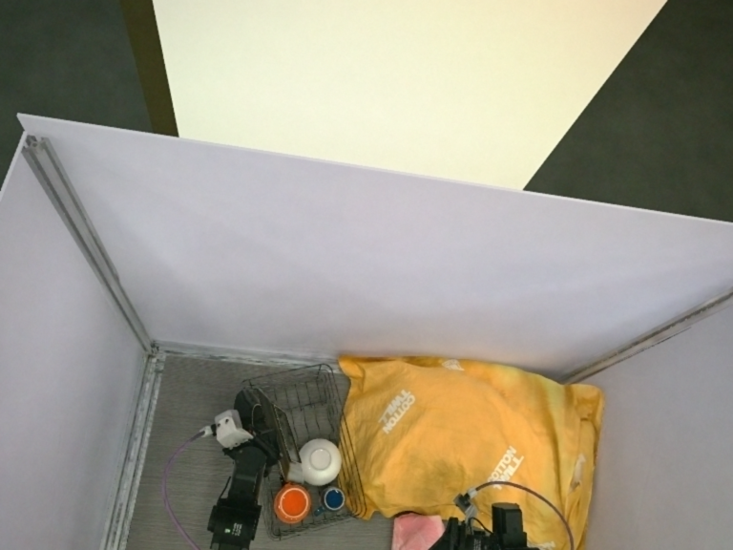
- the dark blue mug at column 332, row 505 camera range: 4.8 feet
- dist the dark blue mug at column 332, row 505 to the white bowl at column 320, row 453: 0.4 feet
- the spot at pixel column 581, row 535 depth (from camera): 5.0 feet
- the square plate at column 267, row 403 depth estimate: 4.3 feet
